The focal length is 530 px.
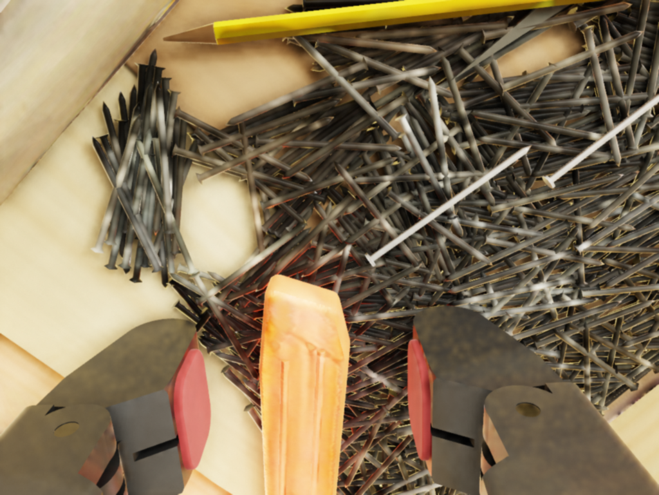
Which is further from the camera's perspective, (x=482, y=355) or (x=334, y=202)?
(x=334, y=202)

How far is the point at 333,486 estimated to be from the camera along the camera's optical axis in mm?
206

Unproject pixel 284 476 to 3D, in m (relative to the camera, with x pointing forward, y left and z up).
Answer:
(0.203, 0.017, -0.088)

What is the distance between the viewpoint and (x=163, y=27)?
0.167 metres

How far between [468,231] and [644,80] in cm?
7.8

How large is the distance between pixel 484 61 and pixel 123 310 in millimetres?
155

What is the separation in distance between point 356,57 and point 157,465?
5.51 inches

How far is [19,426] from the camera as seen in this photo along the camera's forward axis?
137mm

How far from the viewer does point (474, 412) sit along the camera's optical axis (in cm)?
14.9

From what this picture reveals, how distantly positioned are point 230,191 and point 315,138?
1.40 inches

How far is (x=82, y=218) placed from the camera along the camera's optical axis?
0.184m

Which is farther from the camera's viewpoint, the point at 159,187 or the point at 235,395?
the point at 235,395

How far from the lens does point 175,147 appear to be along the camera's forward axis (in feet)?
0.571

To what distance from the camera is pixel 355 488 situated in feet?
0.752

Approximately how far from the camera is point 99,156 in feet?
0.566

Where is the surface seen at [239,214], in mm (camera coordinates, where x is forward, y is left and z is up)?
(189, 32, 12)

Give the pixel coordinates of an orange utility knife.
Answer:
[294, 379]

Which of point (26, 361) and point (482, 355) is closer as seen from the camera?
point (482, 355)

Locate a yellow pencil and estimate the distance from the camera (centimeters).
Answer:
(399, 11), 15.9 centimeters
